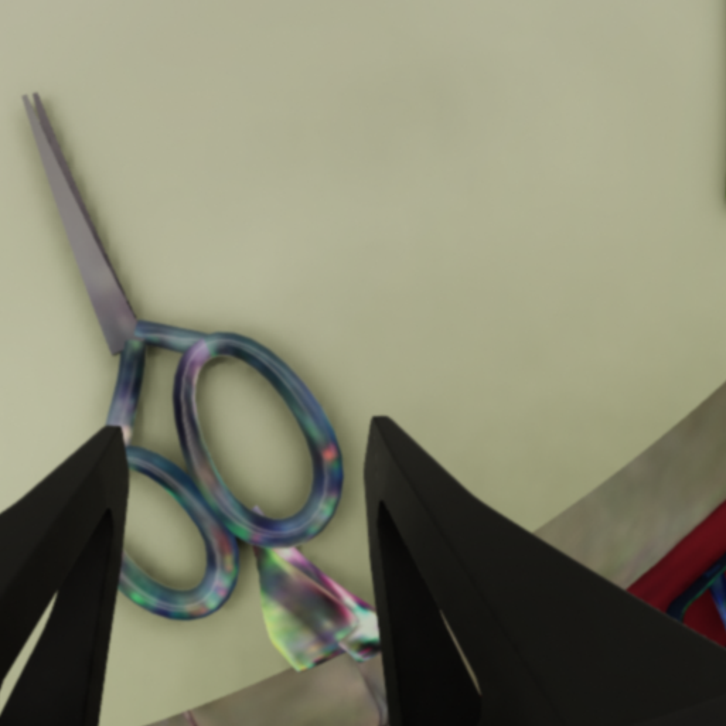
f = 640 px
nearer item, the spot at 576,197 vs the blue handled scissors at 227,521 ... blue handled scissors at 227,521
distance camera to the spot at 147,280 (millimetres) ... 201
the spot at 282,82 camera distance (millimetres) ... 219
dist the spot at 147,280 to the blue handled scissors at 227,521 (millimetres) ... 81
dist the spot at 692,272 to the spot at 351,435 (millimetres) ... 151
